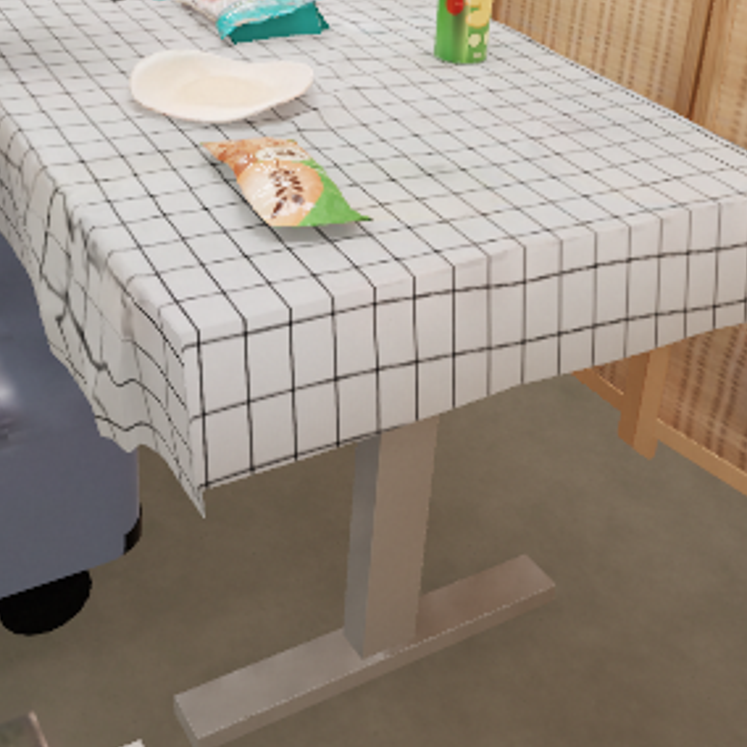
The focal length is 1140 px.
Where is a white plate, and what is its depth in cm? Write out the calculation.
Position in the image: (209, 98)
Opposite edges: (129, 78), (294, 97)
Apparent size = sqrt((294 - 129)^2 + (97 - 78)^2) = 166 px
Real size: about 18.1 cm
Depth = focal length * real size / apparent size = 1140 * 18.1 / 166 = 124.3 cm
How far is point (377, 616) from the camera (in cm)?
142.3
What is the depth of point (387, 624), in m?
1.440
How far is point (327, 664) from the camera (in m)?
1.436
